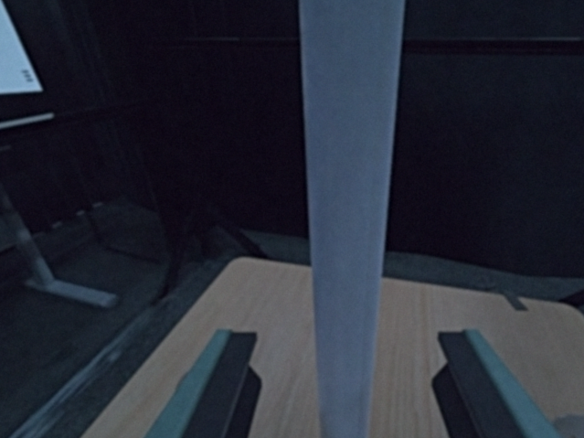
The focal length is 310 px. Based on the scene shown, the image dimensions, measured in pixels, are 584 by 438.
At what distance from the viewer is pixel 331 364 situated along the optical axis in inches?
3.41

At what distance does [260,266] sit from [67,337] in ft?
3.677

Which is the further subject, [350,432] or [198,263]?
[198,263]

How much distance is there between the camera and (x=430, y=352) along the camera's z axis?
0.390 m

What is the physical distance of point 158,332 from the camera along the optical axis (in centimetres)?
128.8

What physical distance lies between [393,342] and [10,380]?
4.424 ft

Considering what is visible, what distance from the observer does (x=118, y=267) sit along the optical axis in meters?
1.696

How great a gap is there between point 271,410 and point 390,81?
1.276 ft

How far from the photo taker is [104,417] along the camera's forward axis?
1.241ft

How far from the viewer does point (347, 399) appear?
0.092 metres

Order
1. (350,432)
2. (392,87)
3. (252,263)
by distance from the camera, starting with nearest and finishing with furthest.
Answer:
1. (392,87)
2. (350,432)
3. (252,263)

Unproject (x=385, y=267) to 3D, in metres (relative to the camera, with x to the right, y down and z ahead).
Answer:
(0.492, 0.246, 1.490)

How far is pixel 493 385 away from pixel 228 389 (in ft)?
0.208

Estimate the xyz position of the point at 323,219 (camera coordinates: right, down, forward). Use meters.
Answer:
(0.008, 0.000, 0.067)

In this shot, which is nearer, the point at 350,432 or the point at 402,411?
the point at 350,432

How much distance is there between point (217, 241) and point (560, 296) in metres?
1.731

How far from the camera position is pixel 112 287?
5.114 feet

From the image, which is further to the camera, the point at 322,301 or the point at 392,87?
the point at 322,301

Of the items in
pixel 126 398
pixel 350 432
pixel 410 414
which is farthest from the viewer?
pixel 126 398

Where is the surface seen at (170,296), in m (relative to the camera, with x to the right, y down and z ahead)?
(-0.496, 0.339, 1.433)

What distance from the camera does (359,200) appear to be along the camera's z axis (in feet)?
0.202

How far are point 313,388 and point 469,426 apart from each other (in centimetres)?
33.7

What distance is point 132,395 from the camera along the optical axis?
1.302ft
